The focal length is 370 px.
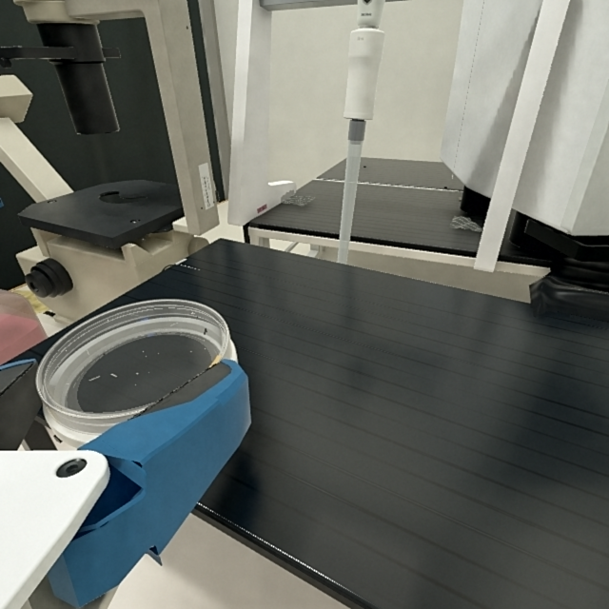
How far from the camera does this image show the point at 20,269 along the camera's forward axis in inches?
27.98

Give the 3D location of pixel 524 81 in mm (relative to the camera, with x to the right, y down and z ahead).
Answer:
(168, -171, 284)

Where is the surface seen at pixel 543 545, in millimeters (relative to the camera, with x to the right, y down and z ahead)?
(93, 94, 144)

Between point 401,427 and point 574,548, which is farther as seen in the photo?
point 401,427

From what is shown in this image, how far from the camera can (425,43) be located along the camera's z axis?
71.0 cm

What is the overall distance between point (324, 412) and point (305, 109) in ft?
2.74

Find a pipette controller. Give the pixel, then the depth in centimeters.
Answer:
[361,93], 31.3 centimeters

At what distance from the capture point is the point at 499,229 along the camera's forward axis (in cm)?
31.4

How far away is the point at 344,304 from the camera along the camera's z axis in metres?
0.29

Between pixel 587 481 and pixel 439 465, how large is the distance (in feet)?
0.21

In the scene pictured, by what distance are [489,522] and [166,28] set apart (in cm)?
40.5

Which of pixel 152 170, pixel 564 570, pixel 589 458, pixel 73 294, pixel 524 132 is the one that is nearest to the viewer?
pixel 564 570

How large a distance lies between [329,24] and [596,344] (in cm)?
79.9

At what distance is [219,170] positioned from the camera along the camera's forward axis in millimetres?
1006

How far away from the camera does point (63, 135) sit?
2.309 feet

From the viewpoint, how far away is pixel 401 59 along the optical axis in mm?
739

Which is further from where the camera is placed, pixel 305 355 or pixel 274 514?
pixel 305 355

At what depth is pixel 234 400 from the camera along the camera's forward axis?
0.485ft
